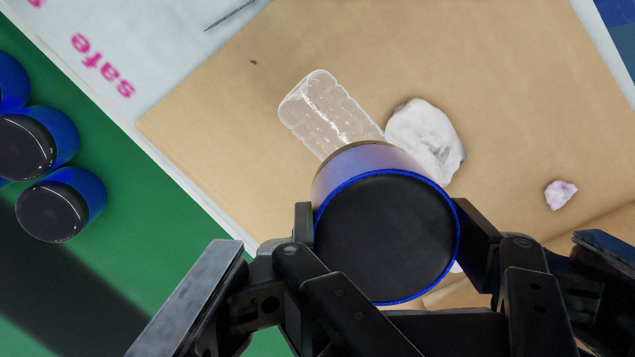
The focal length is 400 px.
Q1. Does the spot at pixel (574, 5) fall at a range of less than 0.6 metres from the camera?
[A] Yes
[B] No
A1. A

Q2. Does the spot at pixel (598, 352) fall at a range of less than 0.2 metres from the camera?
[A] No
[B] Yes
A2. B

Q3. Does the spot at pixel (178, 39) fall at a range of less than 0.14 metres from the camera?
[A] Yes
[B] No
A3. B

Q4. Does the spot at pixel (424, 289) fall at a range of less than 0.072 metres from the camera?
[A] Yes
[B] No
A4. B

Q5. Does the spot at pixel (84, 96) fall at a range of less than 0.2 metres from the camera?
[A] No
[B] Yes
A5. A

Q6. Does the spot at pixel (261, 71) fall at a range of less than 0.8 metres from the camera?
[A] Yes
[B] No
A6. A

